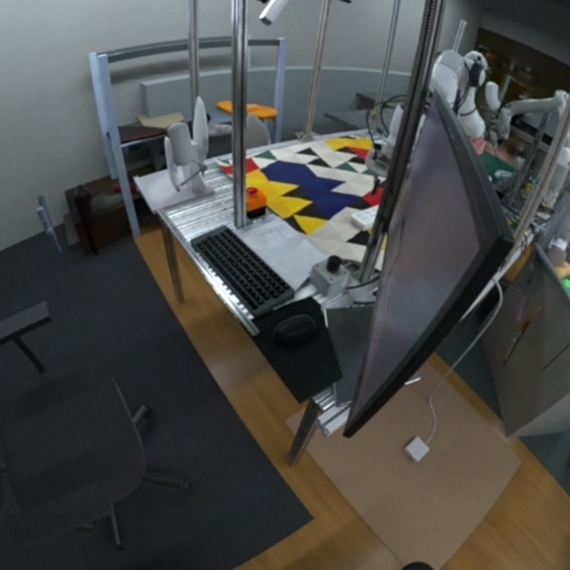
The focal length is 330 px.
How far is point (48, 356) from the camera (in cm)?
146.1
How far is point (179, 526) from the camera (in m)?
1.006
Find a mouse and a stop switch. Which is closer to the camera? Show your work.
Mouse: pixel (289, 330), depth: about 72.3 cm
Stop switch: pixel (326, 280), depth: about 82.1 cm
Compare the depths: 72.3 < 82.1
Closer: mouse
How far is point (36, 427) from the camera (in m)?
0.776
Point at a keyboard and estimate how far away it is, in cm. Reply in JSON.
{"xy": [254, 289], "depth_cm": 83.9}
